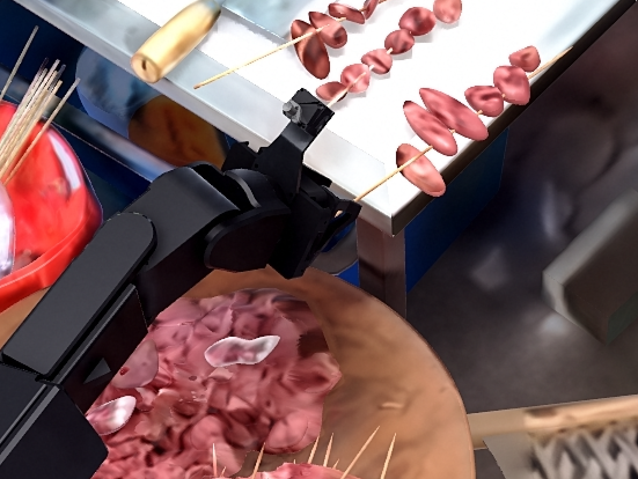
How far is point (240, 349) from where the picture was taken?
2.065m

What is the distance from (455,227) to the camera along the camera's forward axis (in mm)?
2635

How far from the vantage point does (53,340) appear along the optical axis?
177.6cm

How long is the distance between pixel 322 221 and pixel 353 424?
246 millimetres

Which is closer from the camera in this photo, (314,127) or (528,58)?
(314,127)

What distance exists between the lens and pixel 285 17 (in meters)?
2.156

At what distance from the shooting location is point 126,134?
273.2 cm

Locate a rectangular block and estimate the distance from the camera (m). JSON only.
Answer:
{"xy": [624, 234], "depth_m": 2.590}

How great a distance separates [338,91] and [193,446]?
0.320 m

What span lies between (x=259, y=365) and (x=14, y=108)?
51.2 cm

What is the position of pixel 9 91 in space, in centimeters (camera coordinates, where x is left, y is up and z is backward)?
(31.1, 14.9, -252.1)

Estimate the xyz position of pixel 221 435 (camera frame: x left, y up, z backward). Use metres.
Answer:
(0.080, -0.161, -2.059)

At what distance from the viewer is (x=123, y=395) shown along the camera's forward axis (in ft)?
6.726

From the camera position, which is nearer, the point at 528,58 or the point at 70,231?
the point at 528,58

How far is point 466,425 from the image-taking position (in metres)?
2.080

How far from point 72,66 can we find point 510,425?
771mm

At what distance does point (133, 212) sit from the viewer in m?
1.848

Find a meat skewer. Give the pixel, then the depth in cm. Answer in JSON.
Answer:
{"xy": [442, 108], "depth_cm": 207.2}

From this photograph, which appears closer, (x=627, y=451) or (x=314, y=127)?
(x=314, y=127)
